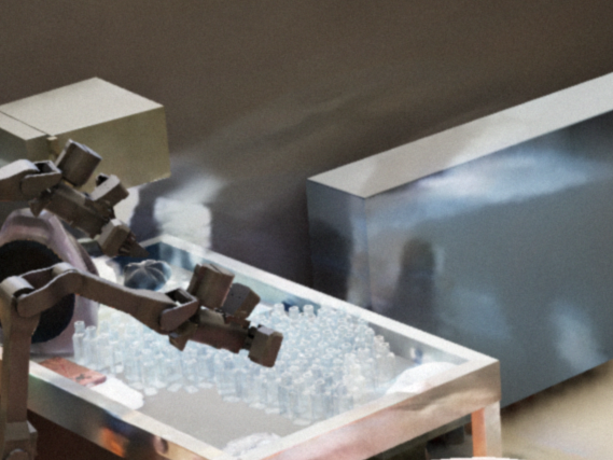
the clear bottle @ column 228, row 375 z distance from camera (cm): 434
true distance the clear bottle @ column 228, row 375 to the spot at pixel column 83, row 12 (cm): 89
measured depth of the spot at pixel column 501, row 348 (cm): 552
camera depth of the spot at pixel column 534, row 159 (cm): 545
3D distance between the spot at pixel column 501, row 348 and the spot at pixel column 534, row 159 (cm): 44
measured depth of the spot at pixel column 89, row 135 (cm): 458
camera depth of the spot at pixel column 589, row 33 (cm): 576
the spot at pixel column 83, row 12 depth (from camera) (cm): 481
